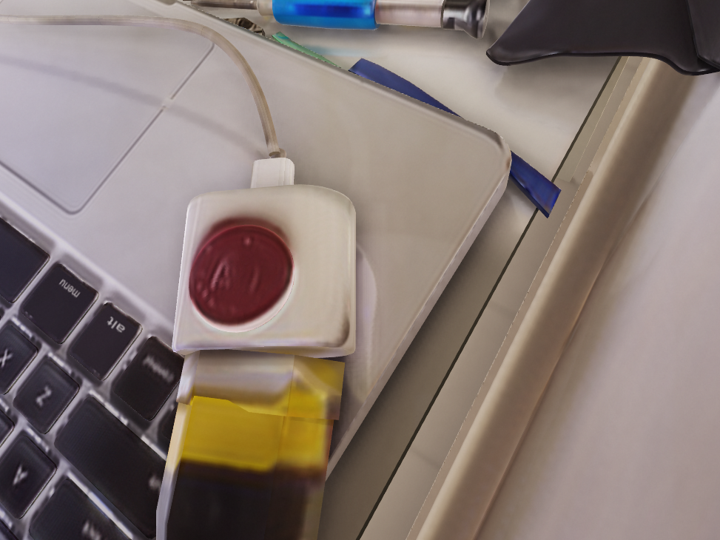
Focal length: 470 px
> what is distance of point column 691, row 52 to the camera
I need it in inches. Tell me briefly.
4.8 inches, roughly.
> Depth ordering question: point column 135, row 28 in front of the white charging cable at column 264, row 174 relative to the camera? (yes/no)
No
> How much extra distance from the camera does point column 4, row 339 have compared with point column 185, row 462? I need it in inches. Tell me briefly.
Close to 1.7 inches.
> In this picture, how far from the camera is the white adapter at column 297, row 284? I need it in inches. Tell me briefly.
Estimated at 3.9 inches.
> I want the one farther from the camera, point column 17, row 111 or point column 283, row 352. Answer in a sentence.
The more distant is point column 17, row 111.
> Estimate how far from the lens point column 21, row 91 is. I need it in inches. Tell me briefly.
Estimated at 6.8 inches.
